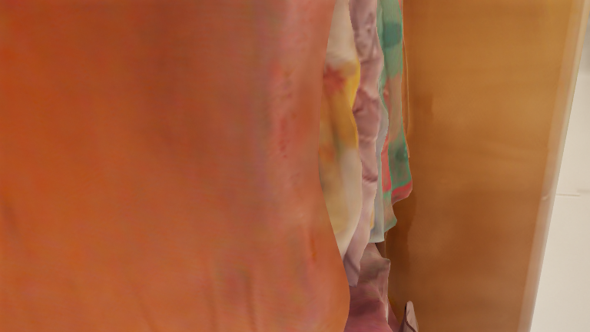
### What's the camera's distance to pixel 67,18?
0.121 metres

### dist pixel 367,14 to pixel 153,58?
0.142 metres

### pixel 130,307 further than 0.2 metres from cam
No

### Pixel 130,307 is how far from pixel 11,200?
0.036 metres

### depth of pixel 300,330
0.146 metres

